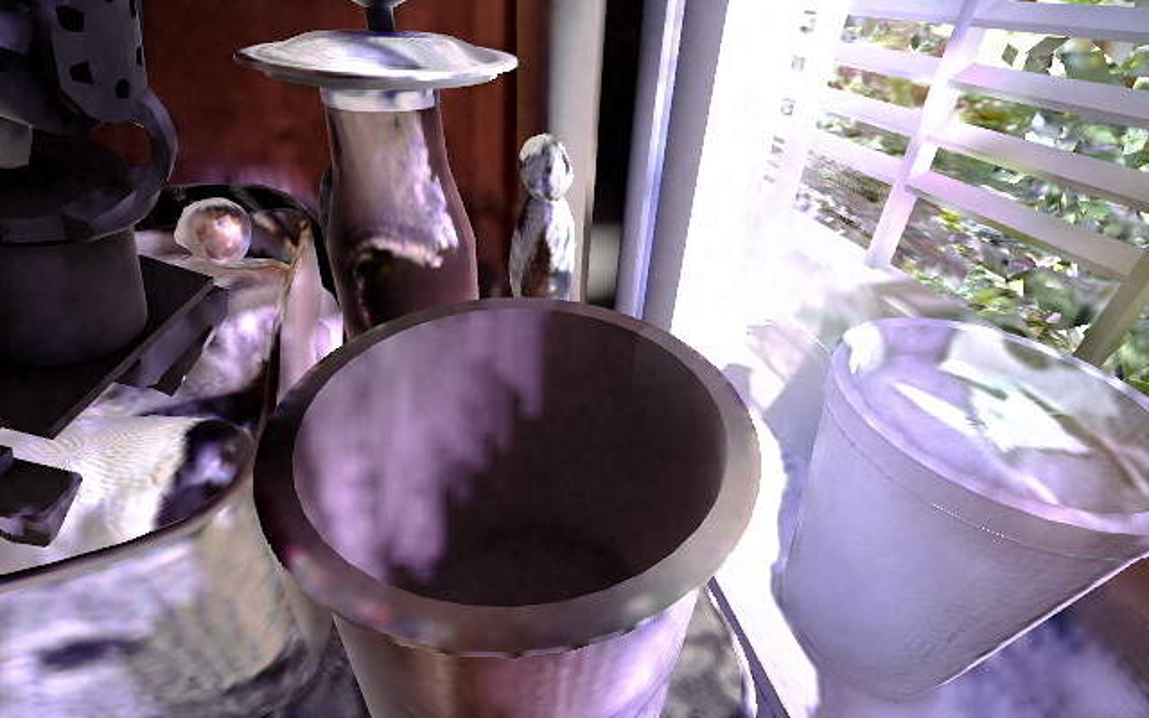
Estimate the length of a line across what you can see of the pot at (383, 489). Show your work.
Real size ≈ 16.0 cm
Edge pixels: (255, 507), (755, 507)
Apparent size = 755 - 255 = 500 px
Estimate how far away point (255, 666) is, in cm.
25.4
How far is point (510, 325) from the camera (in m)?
0.283
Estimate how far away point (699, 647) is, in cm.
32.2
